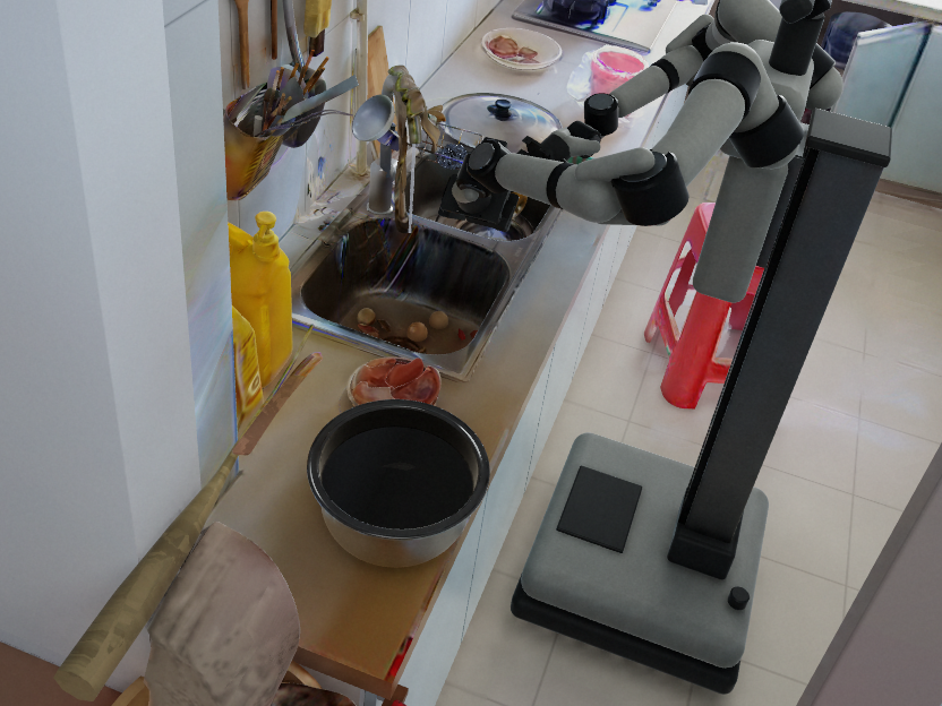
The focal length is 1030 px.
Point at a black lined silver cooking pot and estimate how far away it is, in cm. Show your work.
Location: (392, 470)
Opposite edges: (322, 513), (482, 444)
Apparent span = sqrt((482 - 322)^2 + (513 - 444)^2) = 174 px
Physical span ≈ 25.4 cm
Distance = focal length * physical span / apparent span = 1030 * 25.4 / 174 = 150.4 cm
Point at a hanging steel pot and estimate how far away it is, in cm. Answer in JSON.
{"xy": [291, 22], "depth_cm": 172.7}
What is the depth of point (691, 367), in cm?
279.3
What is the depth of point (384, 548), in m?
1.390
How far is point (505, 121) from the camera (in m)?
2.414
